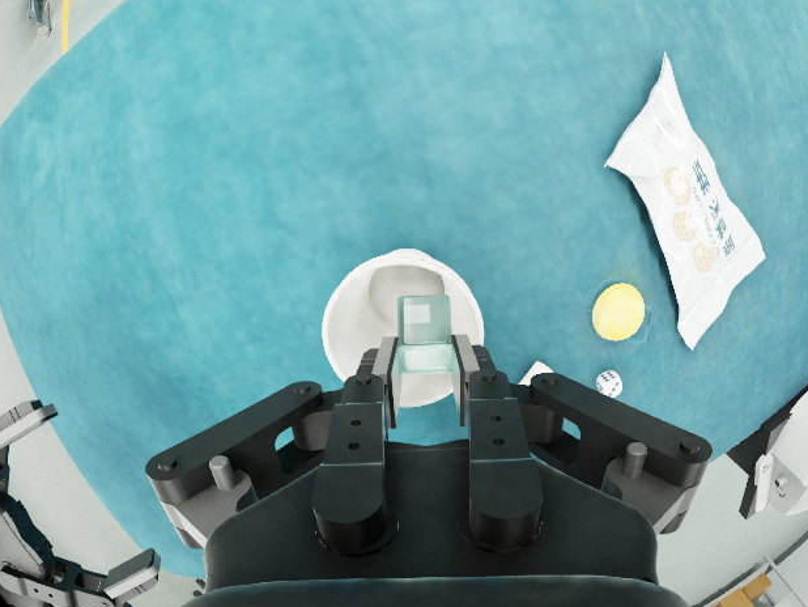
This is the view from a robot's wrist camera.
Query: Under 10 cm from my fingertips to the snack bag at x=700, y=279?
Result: no
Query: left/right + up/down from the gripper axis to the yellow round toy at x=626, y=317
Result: right by 15.3 cm, down by 2.0 cm
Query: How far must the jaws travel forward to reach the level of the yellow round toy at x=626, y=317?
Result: 10.3 cm
